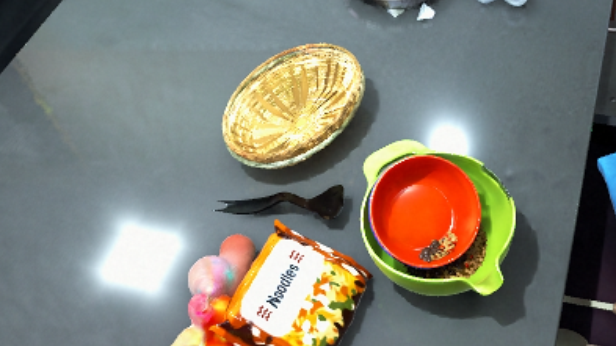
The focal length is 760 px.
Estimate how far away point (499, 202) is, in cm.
96.5
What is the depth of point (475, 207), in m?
0.956
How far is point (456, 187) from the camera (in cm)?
98.0
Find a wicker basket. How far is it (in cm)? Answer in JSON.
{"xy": [254, 144], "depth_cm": 110.5}
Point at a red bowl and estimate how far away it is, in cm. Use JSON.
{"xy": [450, 199], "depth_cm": 98.9}
